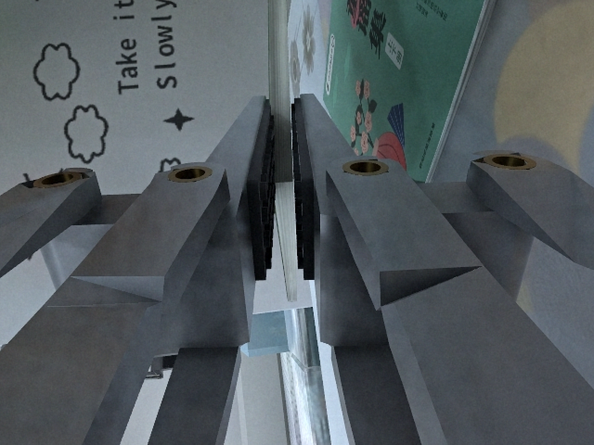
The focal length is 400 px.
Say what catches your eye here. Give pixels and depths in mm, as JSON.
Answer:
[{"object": "book", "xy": [276, 72], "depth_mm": 121}]

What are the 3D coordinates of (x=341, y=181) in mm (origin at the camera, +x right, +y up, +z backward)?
(5, 5, -49)

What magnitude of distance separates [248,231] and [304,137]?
1.21 inches

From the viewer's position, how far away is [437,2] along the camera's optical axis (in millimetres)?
185

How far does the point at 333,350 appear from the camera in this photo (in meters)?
0.062

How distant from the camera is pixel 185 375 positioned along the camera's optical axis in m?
0.057

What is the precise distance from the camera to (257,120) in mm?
98

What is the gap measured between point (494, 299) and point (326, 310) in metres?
0.032

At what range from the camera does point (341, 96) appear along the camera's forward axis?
1.163 ft

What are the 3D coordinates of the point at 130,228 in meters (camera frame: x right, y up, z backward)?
(-0.017, -0.001, -0.039)

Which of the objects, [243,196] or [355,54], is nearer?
[243,196]

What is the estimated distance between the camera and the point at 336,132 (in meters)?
0.086

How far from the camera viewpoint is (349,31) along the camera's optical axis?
0.314m

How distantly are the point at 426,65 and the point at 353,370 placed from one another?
0.605 ft

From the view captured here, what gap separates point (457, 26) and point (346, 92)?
16.9cm

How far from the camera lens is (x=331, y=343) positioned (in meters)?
0.061

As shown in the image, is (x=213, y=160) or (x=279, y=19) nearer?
(x=213, y=160)

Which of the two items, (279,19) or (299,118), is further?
(279,19)
